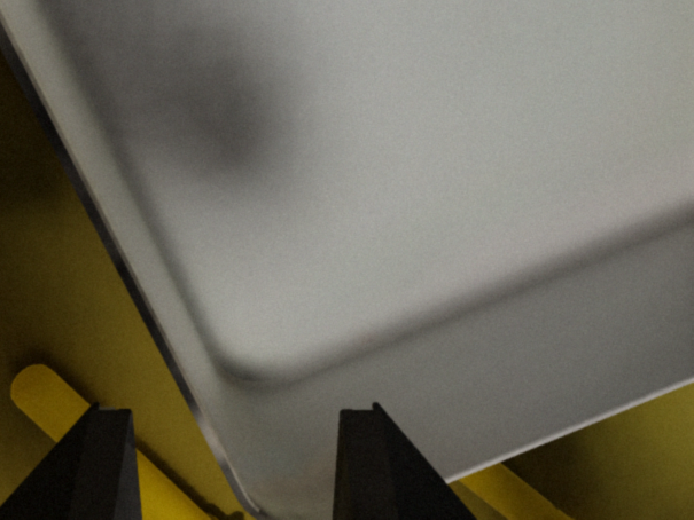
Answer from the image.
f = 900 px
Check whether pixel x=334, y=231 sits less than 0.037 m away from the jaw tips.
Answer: No
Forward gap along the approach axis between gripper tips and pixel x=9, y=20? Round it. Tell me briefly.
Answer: Roughly 0.03 m.
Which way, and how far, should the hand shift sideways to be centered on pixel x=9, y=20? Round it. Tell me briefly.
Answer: About 0.03 m left.
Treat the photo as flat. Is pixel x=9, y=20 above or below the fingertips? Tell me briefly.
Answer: In the photo, pixel x=9, y=20 is above the fingertips.
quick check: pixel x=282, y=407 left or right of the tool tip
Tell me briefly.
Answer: Pixel x=282, y=407? right.
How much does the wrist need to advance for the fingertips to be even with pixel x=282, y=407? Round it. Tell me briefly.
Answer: 0.07 m more.
